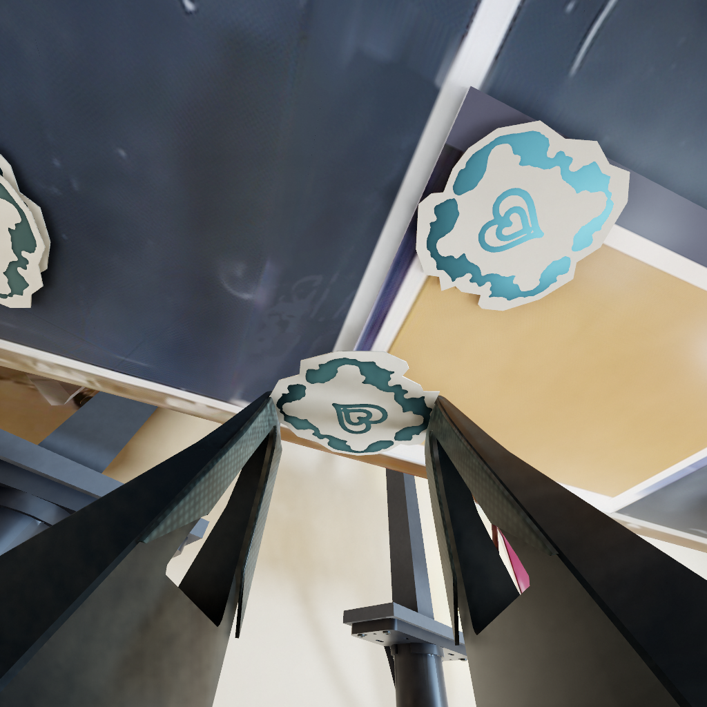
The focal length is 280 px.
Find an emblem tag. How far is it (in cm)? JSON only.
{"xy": [355, 391], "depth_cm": 8.9}
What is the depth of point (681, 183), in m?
0.08
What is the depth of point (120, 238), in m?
0.10
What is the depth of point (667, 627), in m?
0.03
